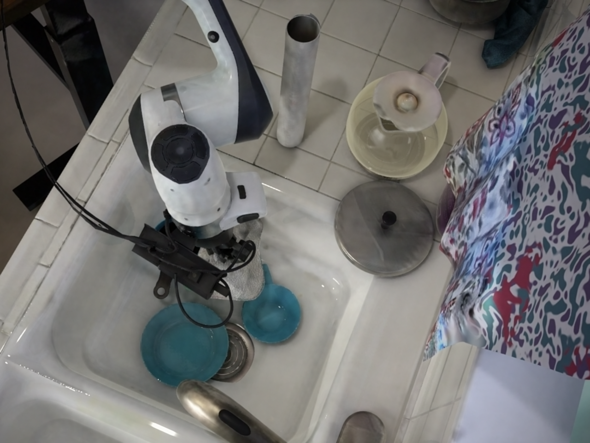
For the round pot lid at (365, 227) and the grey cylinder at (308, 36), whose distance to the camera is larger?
round pot lid
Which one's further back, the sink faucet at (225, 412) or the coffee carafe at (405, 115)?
coffee carafe
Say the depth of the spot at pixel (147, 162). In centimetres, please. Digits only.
89.5
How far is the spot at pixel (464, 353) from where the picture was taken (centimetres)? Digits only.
85.7
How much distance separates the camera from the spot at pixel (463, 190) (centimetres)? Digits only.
74.3
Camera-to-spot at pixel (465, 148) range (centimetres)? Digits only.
74.2
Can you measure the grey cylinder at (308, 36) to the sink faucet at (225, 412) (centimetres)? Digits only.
49.1
